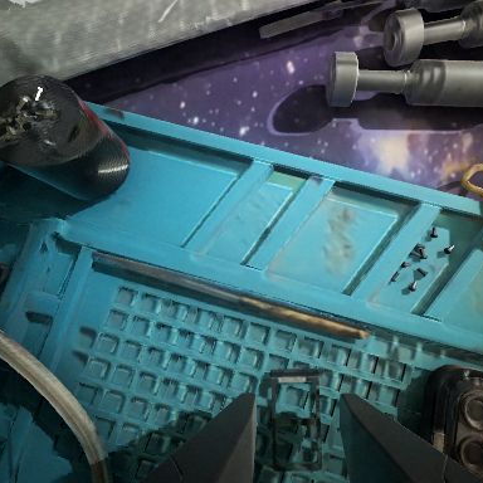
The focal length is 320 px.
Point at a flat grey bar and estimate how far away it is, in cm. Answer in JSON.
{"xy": [274, 30], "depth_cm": 12.5}
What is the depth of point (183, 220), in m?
0.113
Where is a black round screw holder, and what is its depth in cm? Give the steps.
Pixel: (73, 145)
Edges: (37, 178), (77, 97)
Size in the image = √((77 − 37)² + (178 − 97)²) = 90 px
Physical size ≈ 2.6 cm
Distance = focal length × physical size ÷ size in the image = 320 × 2.6 ÷ 90 = 9.2 cm
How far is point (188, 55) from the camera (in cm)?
12.7
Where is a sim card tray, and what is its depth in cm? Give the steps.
Pixel: (294, 375)
Edges: (271, 420), (320, 419)
Size in the image = √((320 − 271)² + (420 − 419)²) = 49 px
Physical size ≈ 1.5 cm
Distance = focal length × physical size ÷ size in the image = 320 × 1.5 ÷ 49 = 9.8 cm
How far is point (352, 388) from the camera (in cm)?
10.4
